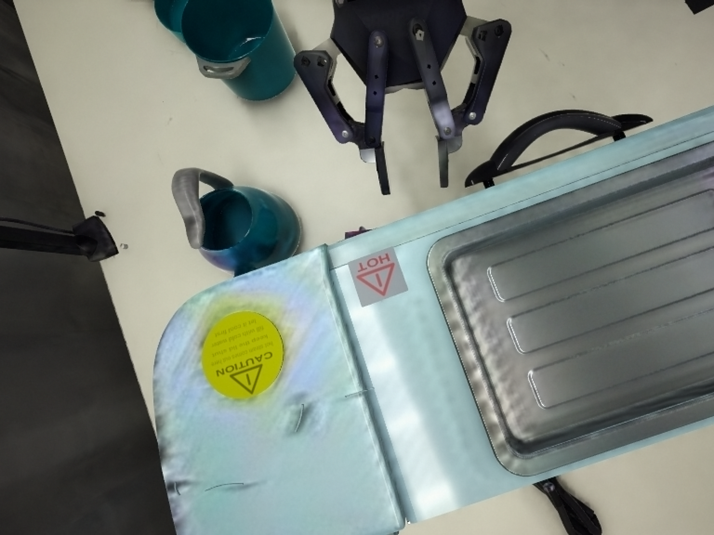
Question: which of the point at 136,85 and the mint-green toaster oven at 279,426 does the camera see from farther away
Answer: the point at 136,85

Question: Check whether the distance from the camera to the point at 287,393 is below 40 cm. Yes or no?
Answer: yes

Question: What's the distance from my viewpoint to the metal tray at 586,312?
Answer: 17.6 cm

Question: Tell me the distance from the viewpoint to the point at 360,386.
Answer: 19.0 cm

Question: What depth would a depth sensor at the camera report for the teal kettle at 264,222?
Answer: 37.8 cm

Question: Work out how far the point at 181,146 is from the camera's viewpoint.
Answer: 48.5 cm

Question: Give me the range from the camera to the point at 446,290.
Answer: 18.8 cm

